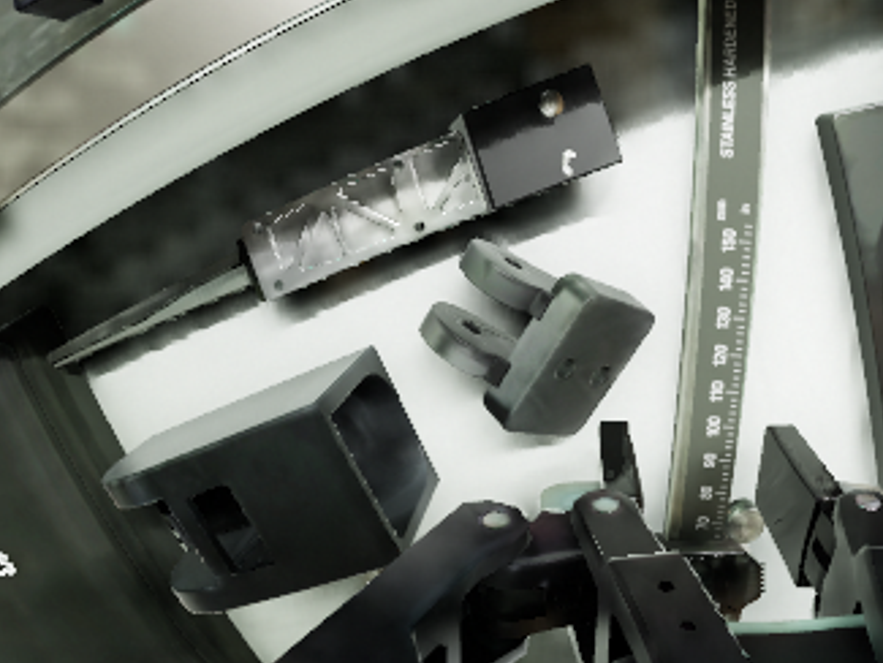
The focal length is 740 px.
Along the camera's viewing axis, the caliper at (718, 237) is 7.0 inches out.
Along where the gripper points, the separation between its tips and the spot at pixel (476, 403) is 1.2 inches.
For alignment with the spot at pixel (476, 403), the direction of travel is left.
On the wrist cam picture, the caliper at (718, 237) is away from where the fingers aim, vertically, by 1.9 inches up.
